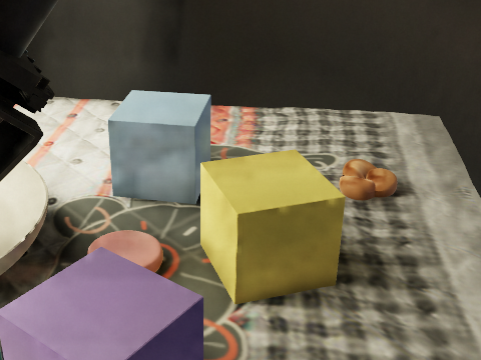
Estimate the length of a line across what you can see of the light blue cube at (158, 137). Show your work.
Real size ≈ 8.1 cm
Edges: (155, 199), (161, 92)
Size in pixels = √((161 - 155)² + (199 - 92)²) = 107 px
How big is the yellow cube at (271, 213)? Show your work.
Real size ≈ 8.2 cm
Edges: (263, 154), (283, 294)
Size in pixels = √((283 - 263)² + (294 - 154)²) = 141 px
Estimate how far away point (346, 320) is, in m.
0.338
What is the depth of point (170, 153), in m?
0.435
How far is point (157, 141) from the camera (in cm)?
43.3
